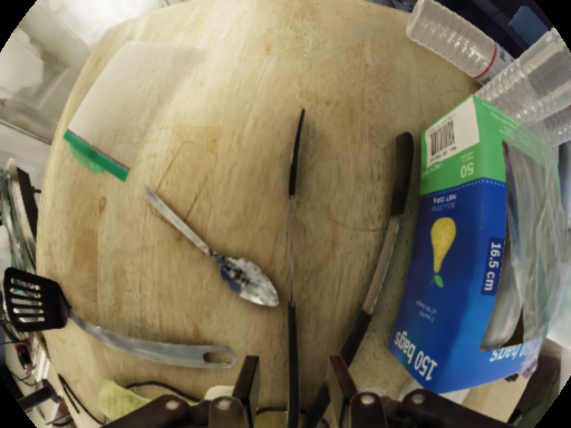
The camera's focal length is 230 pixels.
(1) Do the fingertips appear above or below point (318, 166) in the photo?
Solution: Below.
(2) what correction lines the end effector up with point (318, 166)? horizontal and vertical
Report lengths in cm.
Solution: Right 2.2 centimeters, up 12.9 centimeters.
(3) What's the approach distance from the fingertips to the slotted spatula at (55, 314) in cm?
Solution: 6.0 centimeters.
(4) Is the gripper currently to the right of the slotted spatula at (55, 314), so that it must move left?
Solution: Yes.
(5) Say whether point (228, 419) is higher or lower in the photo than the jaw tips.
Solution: Lower.
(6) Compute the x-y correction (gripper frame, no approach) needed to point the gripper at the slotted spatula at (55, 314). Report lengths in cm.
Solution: Left 29.7 centimeters, down 3.8 centimeters.
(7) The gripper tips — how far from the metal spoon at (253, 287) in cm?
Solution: 7.5 centimeters.
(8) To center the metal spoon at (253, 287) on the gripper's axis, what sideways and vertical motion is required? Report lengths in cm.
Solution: Left 2.8 centimeters, up 3.5 centimeters.
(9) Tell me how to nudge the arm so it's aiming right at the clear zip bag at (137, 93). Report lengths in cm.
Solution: Left 16.8 centimeters, up 22.7 centimeters.
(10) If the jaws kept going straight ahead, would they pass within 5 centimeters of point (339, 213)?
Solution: No.
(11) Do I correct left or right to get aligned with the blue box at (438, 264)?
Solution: Right.
